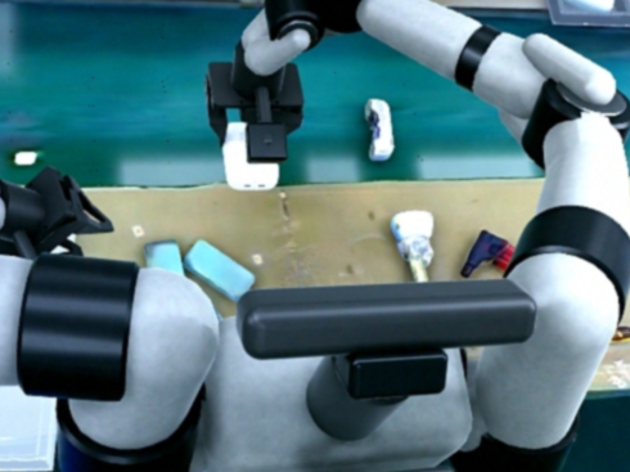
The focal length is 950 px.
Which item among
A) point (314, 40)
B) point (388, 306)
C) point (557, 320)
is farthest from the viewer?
point (314, 40)

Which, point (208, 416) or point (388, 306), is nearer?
point (388, 306)

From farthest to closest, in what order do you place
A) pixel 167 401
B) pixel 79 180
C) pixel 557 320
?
pixel 79 180, pixel 557 320, pixel 167 401

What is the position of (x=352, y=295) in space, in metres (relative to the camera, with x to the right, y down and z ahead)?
(0.022, 0.034, 0.547)

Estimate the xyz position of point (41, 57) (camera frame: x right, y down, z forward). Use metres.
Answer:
(-0.370, -0.242, 1.311)

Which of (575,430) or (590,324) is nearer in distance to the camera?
(590,324)

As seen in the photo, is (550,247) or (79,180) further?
(79,180)

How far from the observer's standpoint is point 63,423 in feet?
2.030

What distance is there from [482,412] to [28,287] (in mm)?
344

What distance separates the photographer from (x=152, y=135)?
1289mm

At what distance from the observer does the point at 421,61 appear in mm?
942

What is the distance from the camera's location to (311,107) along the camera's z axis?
4.448ft

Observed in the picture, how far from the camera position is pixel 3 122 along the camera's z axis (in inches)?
49.51

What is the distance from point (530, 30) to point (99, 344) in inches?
44.13

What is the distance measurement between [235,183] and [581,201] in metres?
0.499

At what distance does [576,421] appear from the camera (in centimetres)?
72.6

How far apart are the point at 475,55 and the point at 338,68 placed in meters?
0.513

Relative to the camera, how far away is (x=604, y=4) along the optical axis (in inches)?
58.52

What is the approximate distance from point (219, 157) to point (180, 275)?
71.7 cm

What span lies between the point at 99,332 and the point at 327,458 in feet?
0.646

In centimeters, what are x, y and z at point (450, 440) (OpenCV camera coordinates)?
(9.7, 14.7, 67.2)

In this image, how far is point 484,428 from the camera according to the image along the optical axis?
706mm

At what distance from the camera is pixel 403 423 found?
66.2 cm
